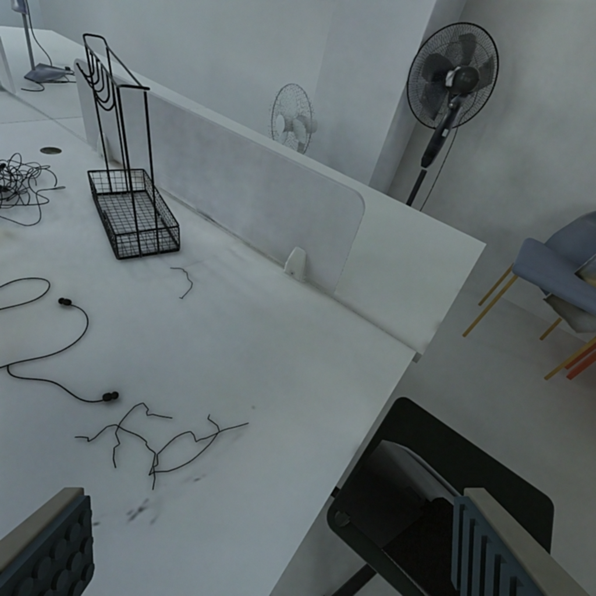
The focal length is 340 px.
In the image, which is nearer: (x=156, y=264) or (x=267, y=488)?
(x=267, y=488)

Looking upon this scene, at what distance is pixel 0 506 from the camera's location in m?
0.337

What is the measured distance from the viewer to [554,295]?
5.305 ft

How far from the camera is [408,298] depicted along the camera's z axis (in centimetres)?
73.8

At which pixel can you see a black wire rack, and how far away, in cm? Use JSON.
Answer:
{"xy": [106, 226], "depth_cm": 67.8}

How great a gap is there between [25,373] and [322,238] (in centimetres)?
48.5

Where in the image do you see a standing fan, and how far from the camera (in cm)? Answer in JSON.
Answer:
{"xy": [463, 86], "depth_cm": 151.4}

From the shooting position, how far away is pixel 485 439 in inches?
55.45

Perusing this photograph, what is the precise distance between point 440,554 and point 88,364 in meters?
0.602

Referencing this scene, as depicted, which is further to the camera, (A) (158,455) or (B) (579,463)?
(B) (579,463)

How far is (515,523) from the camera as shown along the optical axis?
63 millimetres

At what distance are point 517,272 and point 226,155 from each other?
4.743 feet

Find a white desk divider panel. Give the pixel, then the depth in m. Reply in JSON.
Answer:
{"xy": [312, 237], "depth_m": 0.647}

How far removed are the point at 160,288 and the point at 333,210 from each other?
33.0cm

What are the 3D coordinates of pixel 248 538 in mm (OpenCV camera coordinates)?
(-52, 253, 361)

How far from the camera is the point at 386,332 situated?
0.644 meters

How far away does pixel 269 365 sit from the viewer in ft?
1.743

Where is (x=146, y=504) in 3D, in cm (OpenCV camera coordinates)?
(-16.0, 21.9, 36.4)

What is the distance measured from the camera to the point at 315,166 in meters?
1.197

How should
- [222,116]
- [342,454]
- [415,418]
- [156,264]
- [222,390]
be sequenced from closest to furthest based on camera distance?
1. [342,454]
2. [222,390]
3. [156,264]
4. [415,418]
5. [222,116]
